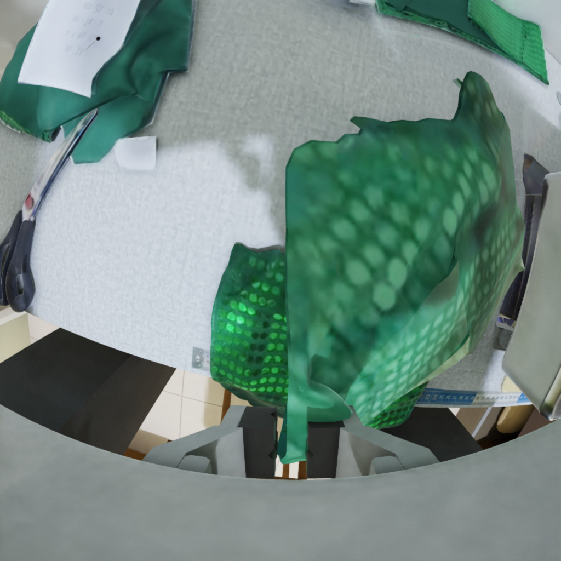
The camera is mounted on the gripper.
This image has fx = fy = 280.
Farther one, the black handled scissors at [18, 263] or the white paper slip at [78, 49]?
the black handled scissors

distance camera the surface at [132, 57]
14.0 centimeters

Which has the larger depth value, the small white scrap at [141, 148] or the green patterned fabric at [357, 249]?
the small white scrap

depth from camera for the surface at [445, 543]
1.5 centimeters

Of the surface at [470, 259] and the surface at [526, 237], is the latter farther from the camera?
yes

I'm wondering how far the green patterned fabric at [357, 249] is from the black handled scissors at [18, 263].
30.2 centimeters

